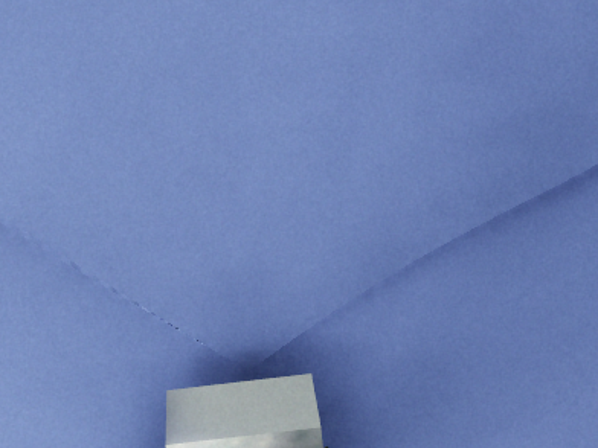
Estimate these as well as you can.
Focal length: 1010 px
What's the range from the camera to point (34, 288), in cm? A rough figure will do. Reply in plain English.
Its depth is about 15 cm.
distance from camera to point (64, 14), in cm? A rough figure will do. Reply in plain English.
Approximately 13 cm.
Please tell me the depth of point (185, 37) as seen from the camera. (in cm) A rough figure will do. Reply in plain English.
Approximately 13 cm.
